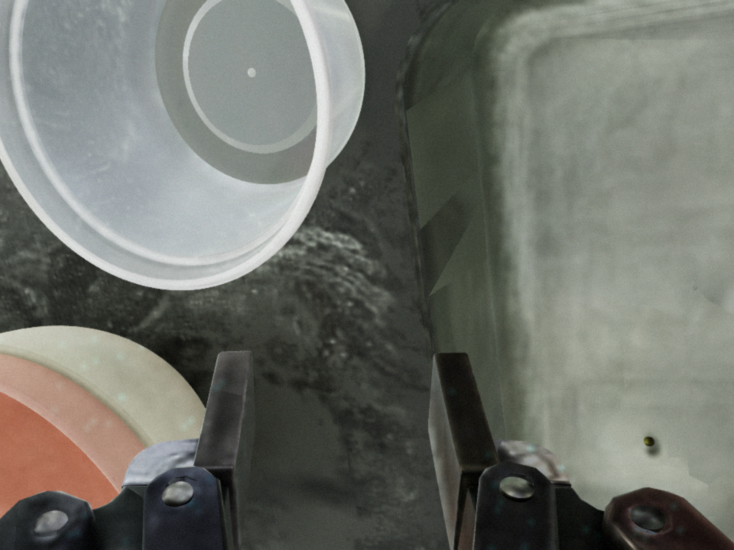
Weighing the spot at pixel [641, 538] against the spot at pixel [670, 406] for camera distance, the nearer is the spot at pixel [641, 538].
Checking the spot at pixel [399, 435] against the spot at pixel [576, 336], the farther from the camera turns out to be the spot at pixel [576, 336].
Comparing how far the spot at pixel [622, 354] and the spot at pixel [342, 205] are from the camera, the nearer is the spot at pixel [342, 205].
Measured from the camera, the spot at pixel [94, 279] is 32.6 cm away.
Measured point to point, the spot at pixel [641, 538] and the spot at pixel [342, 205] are 19.0 cm apart.
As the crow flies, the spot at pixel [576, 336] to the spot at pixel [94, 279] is 27.1 cm.
